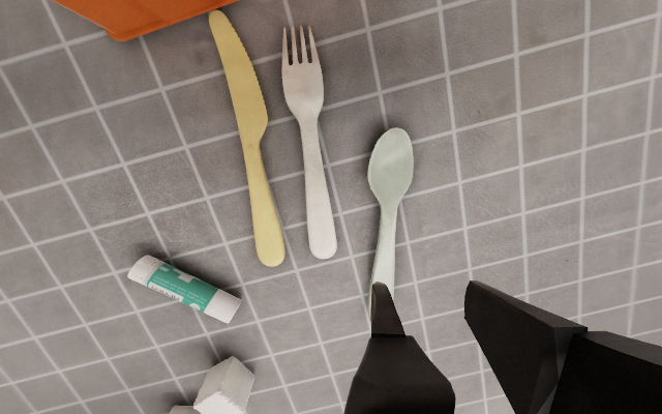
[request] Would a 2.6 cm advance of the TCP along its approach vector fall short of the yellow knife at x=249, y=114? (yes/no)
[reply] yes
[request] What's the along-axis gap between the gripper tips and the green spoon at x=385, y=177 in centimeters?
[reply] 6.3
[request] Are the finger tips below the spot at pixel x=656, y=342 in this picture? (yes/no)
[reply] no
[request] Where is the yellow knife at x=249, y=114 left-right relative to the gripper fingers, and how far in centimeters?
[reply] 10.1 left
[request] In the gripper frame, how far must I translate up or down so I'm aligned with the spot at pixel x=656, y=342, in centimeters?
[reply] 10.7 down
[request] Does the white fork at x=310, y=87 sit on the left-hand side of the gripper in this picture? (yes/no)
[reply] yes
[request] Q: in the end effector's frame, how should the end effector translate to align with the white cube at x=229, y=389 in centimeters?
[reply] 12.9 left / 11.3 down
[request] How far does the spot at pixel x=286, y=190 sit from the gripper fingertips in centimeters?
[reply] 11.3
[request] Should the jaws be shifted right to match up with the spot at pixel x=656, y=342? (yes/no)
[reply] yes
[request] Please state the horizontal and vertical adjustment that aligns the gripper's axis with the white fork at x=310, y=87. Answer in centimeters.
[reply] 5.9 left / 11.2 up
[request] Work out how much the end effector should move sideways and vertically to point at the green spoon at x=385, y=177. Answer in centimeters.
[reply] 0.6 left / 5.4 up
